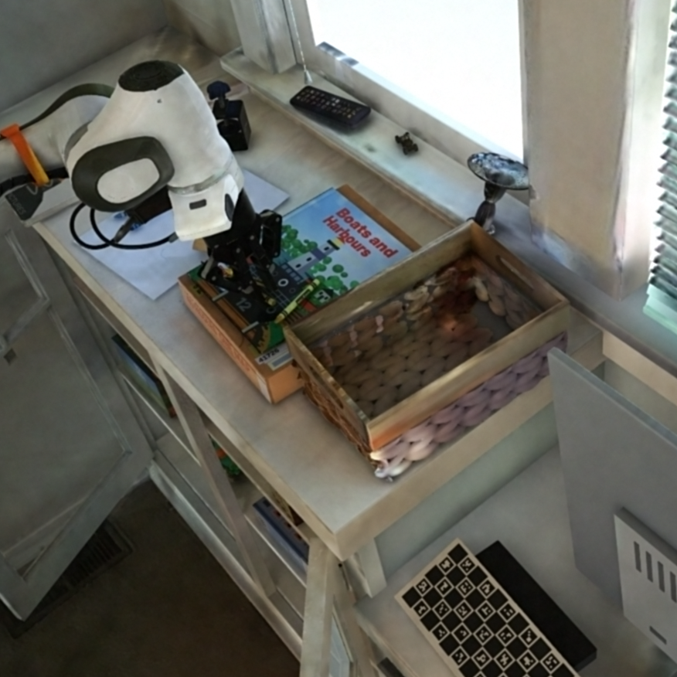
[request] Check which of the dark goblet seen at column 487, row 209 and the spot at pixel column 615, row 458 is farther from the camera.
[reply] The dark goblet seen at column 487, row 209
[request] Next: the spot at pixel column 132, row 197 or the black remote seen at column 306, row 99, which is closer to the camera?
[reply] The spot at pixel column 132, row 197
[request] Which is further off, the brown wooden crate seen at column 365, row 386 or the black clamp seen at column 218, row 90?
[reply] The black clamp
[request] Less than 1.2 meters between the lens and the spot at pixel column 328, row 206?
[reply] No
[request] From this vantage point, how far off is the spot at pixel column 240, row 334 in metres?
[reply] Approx. 1.38 meters
